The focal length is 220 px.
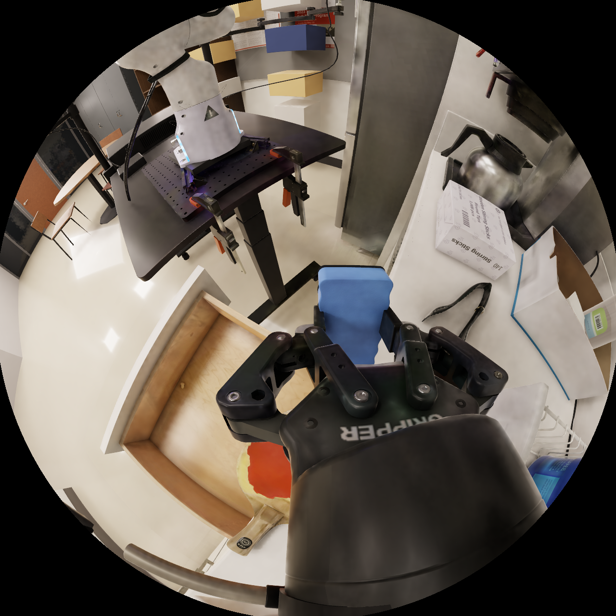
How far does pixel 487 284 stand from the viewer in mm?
278

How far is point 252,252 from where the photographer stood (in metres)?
0.69

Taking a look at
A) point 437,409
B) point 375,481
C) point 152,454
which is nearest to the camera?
point 375,481

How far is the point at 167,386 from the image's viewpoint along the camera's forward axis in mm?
368

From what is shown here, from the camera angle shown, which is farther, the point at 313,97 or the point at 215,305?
the point at 313,97

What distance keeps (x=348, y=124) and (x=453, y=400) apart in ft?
3.12

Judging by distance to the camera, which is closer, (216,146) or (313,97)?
(216,146)

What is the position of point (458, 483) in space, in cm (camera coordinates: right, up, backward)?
(2.7, -3.1, -2.2)

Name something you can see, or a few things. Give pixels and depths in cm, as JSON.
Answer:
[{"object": "steel coffee carafe", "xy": [501, 169], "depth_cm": 25.4}, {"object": "white dish rack", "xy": [519, 423], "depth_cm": 11.5}, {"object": "open cardboard box", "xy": [551, 307], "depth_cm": 18.2}, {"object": "white printed packet", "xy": [476, 224], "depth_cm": 26.0}]

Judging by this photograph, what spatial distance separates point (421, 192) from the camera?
14.87 inches

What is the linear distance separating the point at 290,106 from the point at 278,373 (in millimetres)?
1754

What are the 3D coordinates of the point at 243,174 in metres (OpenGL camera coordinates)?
(-0.139, 0.287, -0.387)

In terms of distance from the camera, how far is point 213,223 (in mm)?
373

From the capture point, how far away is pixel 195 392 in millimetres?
393

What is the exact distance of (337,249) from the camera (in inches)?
53.14

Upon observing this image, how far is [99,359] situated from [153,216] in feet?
5.12

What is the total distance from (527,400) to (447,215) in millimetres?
300

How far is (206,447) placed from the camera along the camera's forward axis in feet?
1.15
